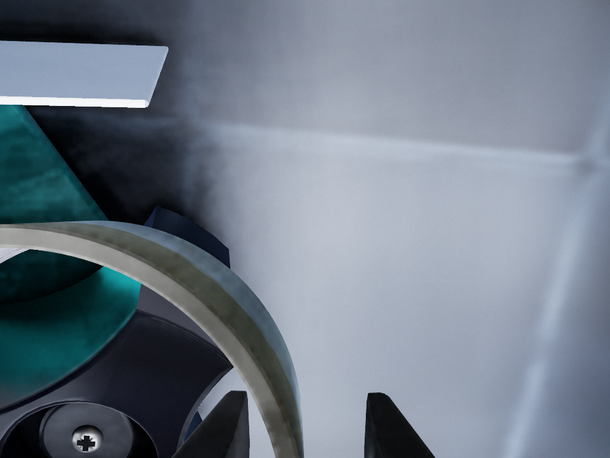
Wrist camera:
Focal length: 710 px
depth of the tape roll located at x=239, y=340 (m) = 0.100
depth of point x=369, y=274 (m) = 0.188
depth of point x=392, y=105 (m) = 0.172
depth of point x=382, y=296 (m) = 0.191
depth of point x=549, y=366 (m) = 0.207
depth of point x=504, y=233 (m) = 0.189
